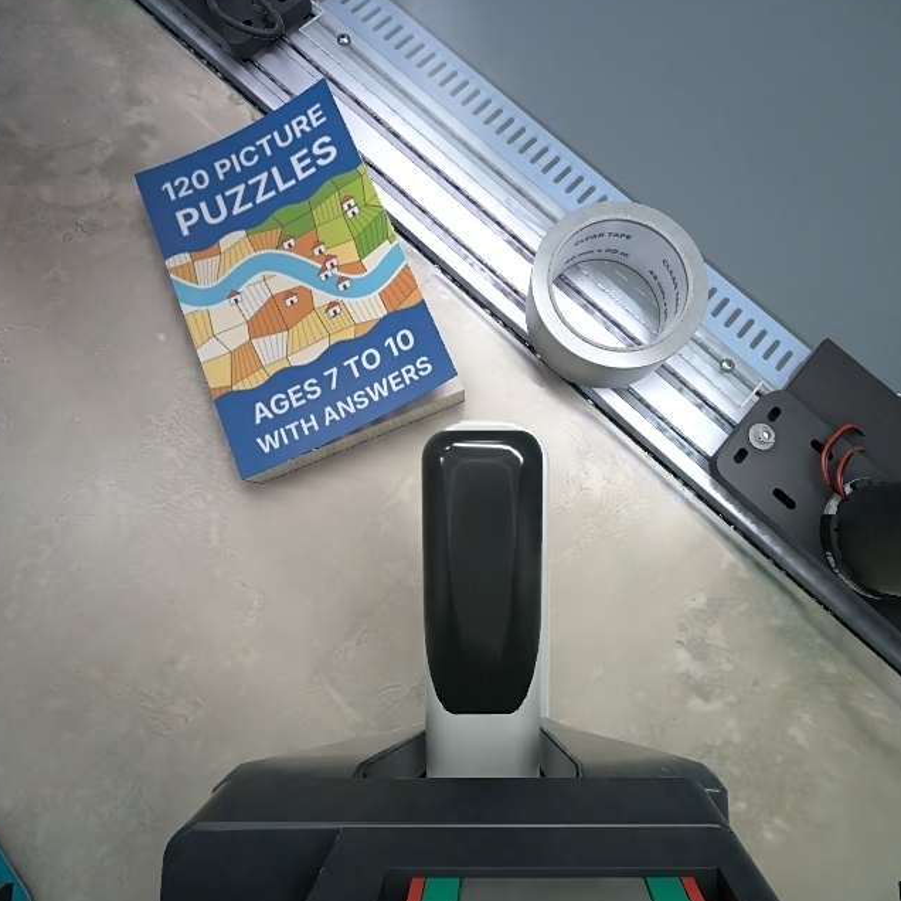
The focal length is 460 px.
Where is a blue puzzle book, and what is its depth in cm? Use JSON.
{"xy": [315, 261], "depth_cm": 25.5}
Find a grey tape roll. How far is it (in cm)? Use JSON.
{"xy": [628, 242], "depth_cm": 28.3}
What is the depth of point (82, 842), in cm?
22.7
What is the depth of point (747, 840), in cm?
24.9
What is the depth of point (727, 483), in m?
0.277
